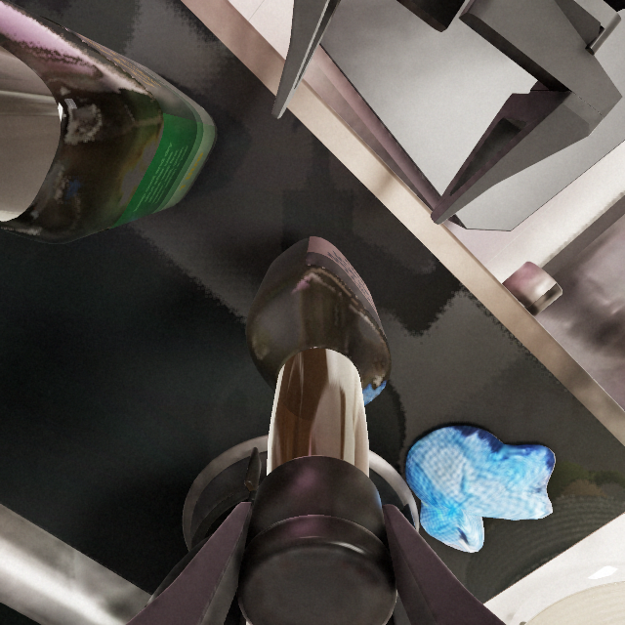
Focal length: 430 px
Q: Work out how far the oyster sauce bottle located at (330, 341) is from the camera's viewpoint.
A: roughly 15.9 centimeters
Q: Work out how far the blue cloth located at (448, 470) is from the camera's viewpoint.
A: roughly 36.5 centimeters
Q: Work out how far the spot at (200, 450) is from the camera's viewpoint.
A: roughly 37.9 centimeters
Q: Work out how far the spot at (461, 70) is from the camera's viewpoint.
A: roughly 74.5 centimeters
Q: Work out how far the spot at (183, 136) is from the camera's viewpoint.
A: roughly 21.2 centimeters
